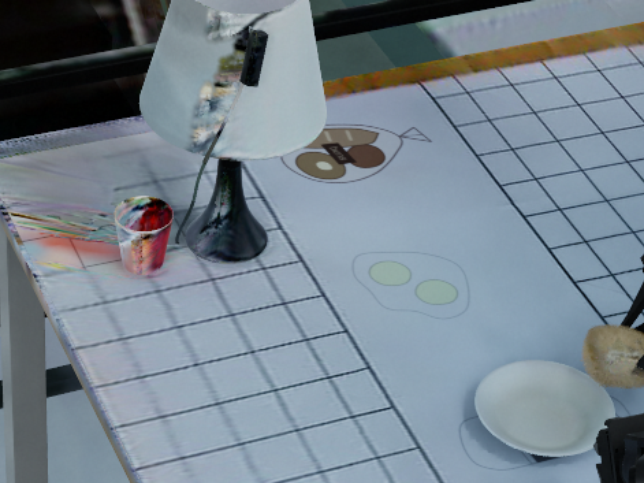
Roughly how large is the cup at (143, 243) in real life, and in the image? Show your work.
Real span ≈ 9.5 cm
Opposite edges: (143, 196), (143, 275)
Apparent span = 275 - 196 = 79 px
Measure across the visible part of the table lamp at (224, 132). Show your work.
Real span ≈ 19.2 cm
Opposite edges: (154, 132), (320, 132)
Apparent span = 320 - 154 = 166 px
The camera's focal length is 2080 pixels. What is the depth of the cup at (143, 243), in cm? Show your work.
Depth = focal length · real span / apparent span = 2080 · 9.5 / 79 = 250.1 cm
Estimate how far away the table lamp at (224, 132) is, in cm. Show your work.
Depth = focal length · real span / apparent span = 2080 · 19.2 / 166 = 240.6 cm
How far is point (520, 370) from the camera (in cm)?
236.5
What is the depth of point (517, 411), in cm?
233.0
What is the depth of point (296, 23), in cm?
230.8
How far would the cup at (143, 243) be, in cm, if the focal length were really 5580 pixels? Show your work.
Depth = focal length · real span / apparent span = 5580 · 9.5 / 79 = 671.0 cm
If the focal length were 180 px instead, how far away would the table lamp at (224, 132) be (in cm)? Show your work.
Depth = focal length · real span / apparent span = 180 · 19.2 / 166 = 20.8 cm
